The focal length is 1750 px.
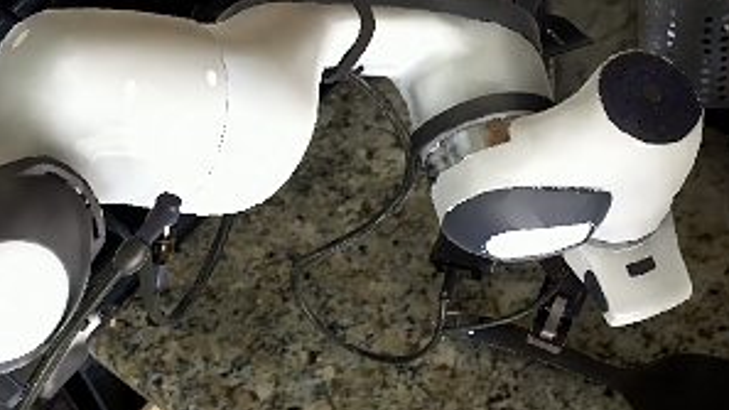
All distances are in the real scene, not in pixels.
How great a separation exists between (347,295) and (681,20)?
0.383 meters

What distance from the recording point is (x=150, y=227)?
0.886 m

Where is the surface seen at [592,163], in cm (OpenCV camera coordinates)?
(14.5, -2.6, 111.3)

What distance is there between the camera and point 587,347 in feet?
5.035

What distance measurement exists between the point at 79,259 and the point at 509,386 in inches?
27.50

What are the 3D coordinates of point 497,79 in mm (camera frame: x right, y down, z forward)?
(86, -81, 1144)

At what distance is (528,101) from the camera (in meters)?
1.141

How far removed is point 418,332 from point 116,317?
0.921ft

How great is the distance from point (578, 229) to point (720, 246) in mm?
465

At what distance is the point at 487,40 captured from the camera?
45.53 inches

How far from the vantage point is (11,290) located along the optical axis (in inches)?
33.95

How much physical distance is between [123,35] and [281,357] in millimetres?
666

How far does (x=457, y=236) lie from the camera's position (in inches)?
45.11

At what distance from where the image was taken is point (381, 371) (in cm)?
154.6

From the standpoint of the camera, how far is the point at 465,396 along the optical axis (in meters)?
1.523

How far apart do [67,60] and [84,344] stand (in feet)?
2.380

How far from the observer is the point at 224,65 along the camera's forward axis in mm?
971

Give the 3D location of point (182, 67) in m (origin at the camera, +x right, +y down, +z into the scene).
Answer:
(-0.099, -0.074, 0.950)
